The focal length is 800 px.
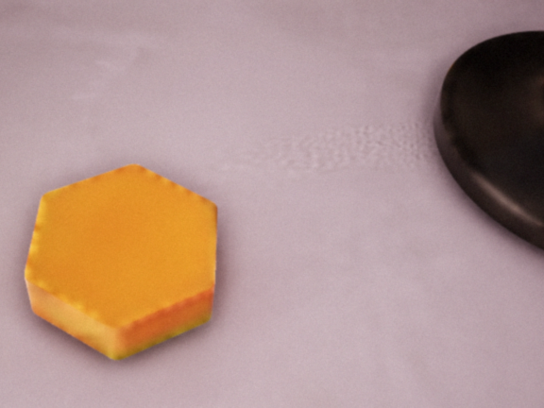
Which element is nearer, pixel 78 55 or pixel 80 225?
pixel 80 225

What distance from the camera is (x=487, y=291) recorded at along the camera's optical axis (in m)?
0.222

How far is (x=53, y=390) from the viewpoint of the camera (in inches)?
7.41

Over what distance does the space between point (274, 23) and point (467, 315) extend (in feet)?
0.431

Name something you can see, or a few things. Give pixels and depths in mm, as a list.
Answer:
- orange hexagonal block [119,252]: 197 mm

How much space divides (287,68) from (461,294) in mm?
101

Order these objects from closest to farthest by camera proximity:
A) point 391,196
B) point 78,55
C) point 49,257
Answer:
1. point 49,257
2. point 391,196
3. point 78,55

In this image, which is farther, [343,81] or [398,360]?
[343,81]

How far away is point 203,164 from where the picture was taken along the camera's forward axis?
241mm

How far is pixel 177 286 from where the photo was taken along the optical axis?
0.192 metres

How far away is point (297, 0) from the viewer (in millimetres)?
300

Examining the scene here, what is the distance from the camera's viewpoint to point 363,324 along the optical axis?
8.27 inches

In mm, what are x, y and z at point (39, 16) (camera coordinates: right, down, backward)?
(-82, -66, -278)

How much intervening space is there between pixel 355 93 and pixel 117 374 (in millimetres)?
128

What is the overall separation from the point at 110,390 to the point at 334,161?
100 mm

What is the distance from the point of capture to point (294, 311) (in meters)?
0.210

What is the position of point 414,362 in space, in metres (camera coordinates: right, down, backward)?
(0.036, 0.040, -0.204)

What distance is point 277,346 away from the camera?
20.3 centimetres
